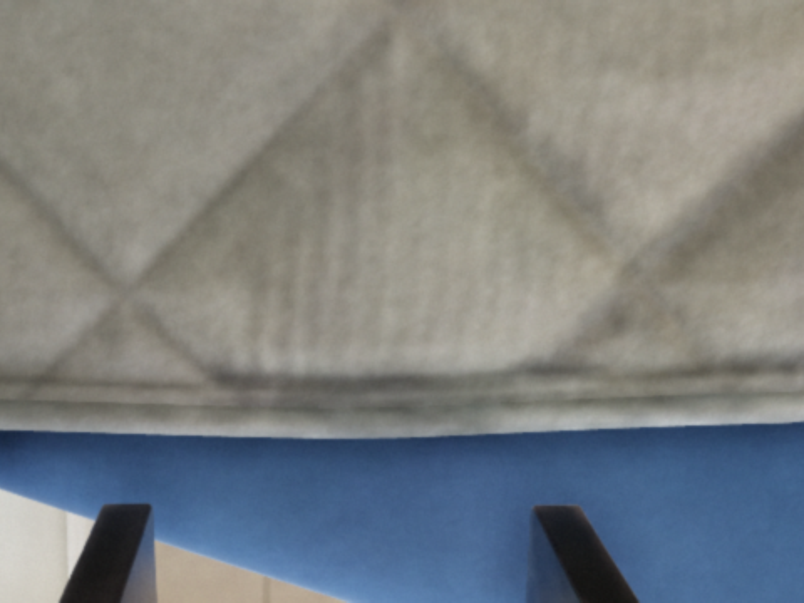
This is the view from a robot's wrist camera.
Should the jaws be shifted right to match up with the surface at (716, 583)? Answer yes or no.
Yes
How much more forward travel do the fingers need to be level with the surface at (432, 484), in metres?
0.013
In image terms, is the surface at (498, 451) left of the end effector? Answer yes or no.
No
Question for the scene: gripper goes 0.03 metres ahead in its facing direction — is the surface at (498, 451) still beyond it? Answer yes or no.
No
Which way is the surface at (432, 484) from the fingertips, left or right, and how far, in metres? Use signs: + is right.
+0.015
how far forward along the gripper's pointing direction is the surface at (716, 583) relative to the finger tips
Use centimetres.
1.3
